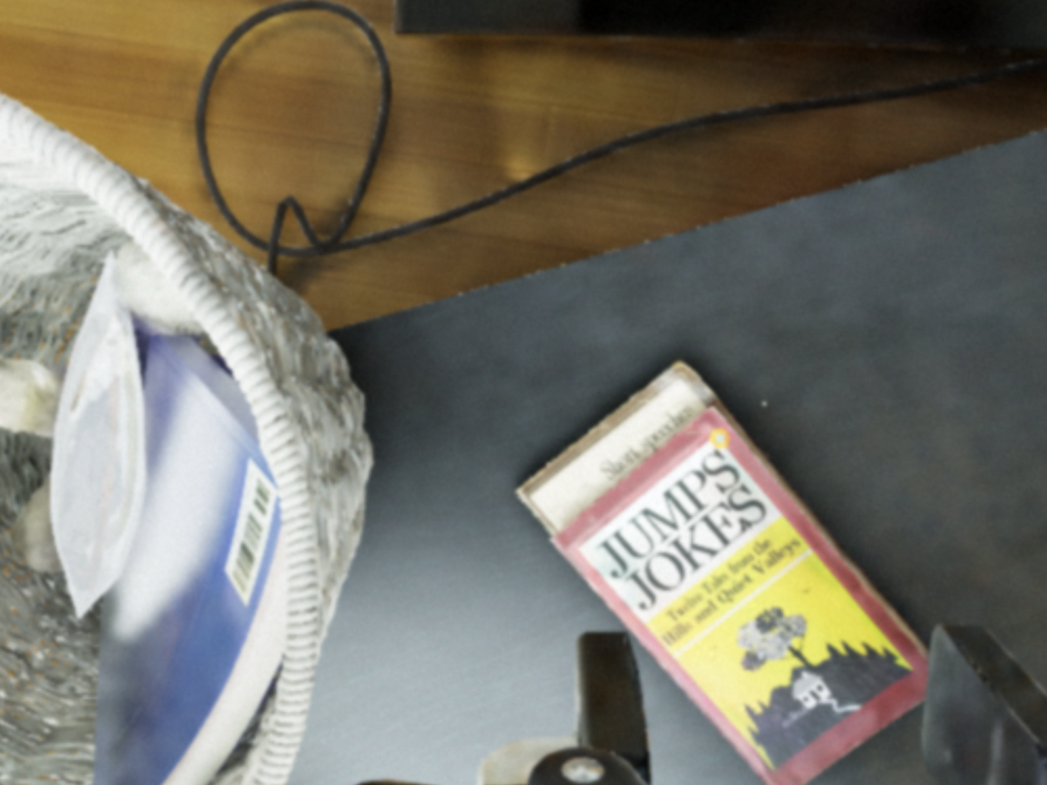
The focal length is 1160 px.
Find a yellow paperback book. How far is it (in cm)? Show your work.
Position in the image: (717, 582)
Edges: (634, 469), (864, 740)
Size in pixels = sqrt((864 - 634)^2 + (740 - 469)^2) = 355 px
True size ≈ 17.7 cm
Distance from the camera = focal length * true size / size in pixels = 1160 * 17.7 / 355 = 57.8 cm
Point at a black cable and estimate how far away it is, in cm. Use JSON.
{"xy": [503, 193], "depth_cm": 98.9}
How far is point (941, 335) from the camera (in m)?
0.56
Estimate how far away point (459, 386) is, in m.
0.58
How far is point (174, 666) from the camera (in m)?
0.42
